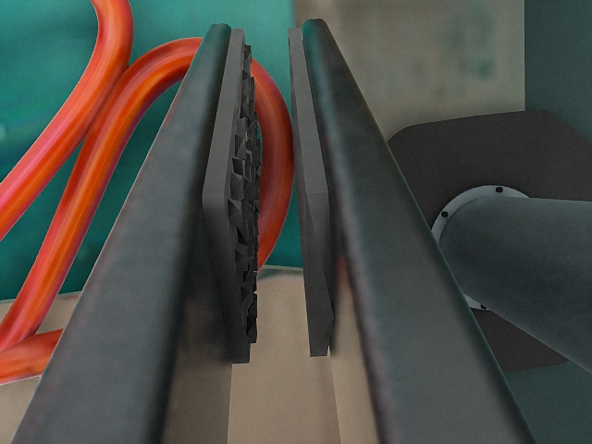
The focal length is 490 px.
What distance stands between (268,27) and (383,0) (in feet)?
2.66

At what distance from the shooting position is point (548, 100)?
865 millimetres

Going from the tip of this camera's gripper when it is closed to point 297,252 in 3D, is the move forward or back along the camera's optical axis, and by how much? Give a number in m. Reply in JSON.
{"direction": "forward", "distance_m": 0.032}

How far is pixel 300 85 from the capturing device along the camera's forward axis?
6.3 cm

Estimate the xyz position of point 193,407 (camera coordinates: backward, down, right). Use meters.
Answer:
(-0.035, 0.013, -0.007)

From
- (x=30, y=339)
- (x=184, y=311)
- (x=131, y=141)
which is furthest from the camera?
(x=131, y=141)

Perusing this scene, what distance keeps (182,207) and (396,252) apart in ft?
0.06

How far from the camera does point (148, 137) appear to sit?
0.389ft

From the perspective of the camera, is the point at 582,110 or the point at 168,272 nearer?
the point at 168,272

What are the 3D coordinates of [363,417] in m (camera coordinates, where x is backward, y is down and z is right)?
(-0.031, 0.012, 0.004)

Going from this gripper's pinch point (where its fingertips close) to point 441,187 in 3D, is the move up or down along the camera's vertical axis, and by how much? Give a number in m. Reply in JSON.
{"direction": "up", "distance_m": 0.035}

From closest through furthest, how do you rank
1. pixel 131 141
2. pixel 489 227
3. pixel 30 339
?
pixel 30 339 < pixel 131 141 < pixel 489 227

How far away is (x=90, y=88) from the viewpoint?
0.293 ft

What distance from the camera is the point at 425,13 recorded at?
844 mm

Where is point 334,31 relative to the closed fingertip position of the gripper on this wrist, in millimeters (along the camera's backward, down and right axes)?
(-753, -304, 71)

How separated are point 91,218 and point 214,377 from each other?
59mm

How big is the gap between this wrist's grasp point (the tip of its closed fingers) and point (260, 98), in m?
0.005

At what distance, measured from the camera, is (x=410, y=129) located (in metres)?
0.82

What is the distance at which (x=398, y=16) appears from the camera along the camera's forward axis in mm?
843

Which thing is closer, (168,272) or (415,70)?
(168,272)

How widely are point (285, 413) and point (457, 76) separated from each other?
841 millimetres

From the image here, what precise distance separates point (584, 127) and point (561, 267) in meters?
0.53

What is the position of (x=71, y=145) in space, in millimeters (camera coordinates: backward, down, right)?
(-91, -14, -41)

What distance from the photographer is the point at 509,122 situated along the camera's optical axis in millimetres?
819

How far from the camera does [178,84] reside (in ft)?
0.39

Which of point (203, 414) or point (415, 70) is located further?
point (415, 70)

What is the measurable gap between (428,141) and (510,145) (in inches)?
5.42
